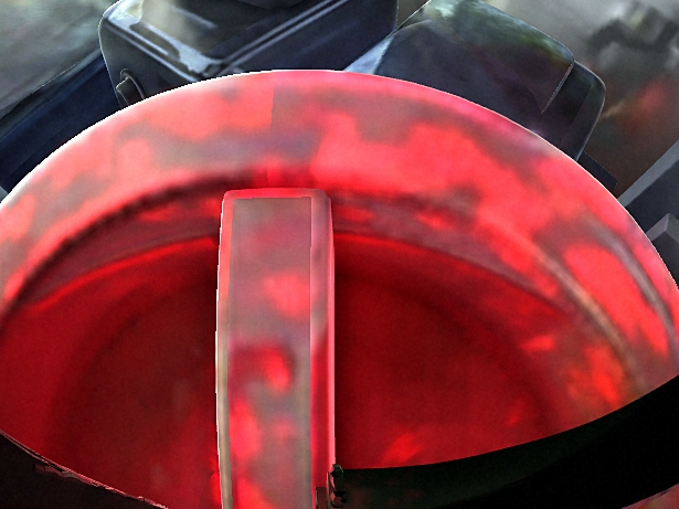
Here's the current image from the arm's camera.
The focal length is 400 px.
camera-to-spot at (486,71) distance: 25.3 cm.
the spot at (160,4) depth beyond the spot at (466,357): 16.9 cm.
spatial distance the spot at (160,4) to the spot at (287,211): 29.0 cm.
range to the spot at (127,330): 7.6 cm.
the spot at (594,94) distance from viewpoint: 25.6 cm.
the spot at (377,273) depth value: 7.6 cm.
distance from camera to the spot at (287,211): 5.6 cm.
